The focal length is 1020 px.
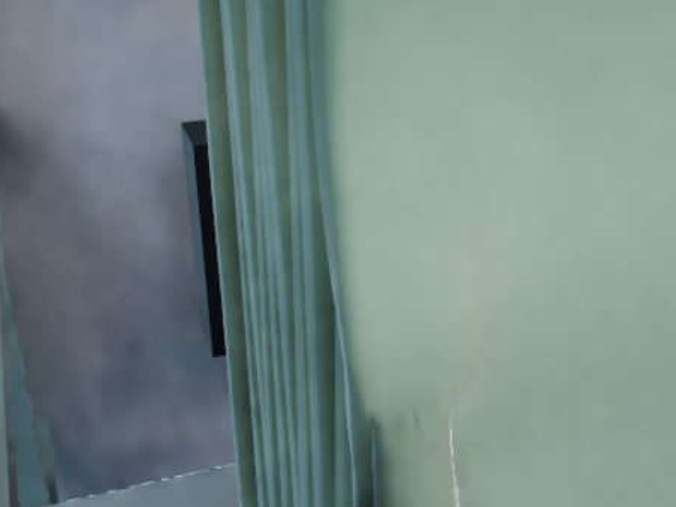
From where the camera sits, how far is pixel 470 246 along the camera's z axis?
0.11 metres

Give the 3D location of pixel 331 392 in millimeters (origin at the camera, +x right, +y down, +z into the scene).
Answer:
(-1, 20, 147)

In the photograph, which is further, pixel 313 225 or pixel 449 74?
pixel 313 225

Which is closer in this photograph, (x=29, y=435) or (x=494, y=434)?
(x=494, y=434)

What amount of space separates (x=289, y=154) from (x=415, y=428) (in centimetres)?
5.8

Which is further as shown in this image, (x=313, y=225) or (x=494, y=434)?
(x=313, y=225)

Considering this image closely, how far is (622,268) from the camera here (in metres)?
0.12

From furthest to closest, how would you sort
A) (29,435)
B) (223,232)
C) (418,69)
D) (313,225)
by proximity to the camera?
(29,435)
(223,232)
(313,225)
(418,69)

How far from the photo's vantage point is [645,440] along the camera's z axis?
0.459ft

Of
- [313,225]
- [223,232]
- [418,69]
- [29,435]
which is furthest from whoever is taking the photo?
[29,435]

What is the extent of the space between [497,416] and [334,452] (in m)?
0.04

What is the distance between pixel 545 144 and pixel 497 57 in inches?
0.46

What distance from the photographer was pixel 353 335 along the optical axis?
0.339ft

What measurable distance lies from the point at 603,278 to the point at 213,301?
0.96m

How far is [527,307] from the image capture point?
0.372 ft

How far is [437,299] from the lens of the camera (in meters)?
0.10

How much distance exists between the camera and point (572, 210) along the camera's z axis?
11.5 centimetres

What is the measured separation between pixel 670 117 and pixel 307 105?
1.75 inches

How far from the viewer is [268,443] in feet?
0.64

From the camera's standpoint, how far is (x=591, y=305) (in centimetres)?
12.2

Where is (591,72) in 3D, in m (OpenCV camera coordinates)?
(0.028, -0.020, 0.111)

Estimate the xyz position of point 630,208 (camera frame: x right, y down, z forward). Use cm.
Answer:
(3.5, -0.5, 12.0)
